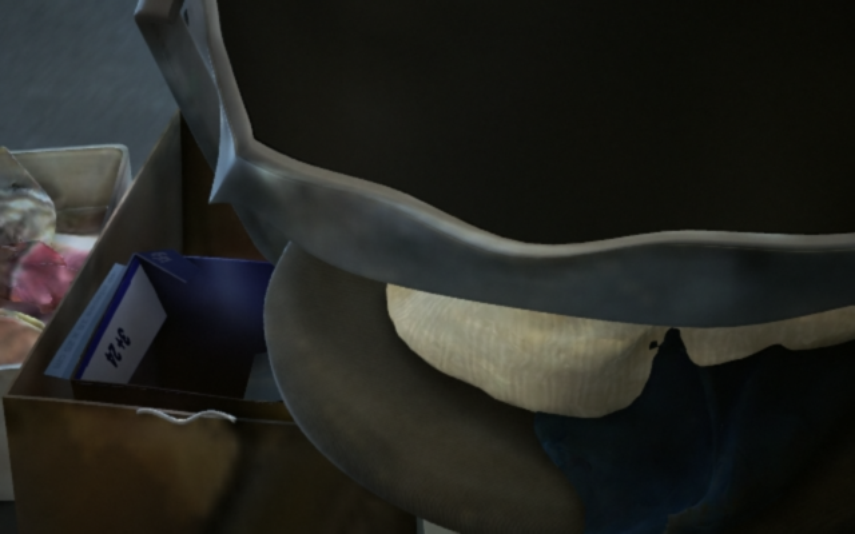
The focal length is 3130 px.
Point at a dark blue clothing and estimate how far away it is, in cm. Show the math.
Pixel: (621, 475)
Edges: (534, 430), (835, 430)
Span in the image = 835 - 534 = 301 px
True span ~ 17.3 cm
Distance = focal length * true span / span in the image = 3130 * 17.3 / 301 = 179.9 cm
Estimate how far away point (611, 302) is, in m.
1.620
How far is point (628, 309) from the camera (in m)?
1.620
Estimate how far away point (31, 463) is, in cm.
270.7
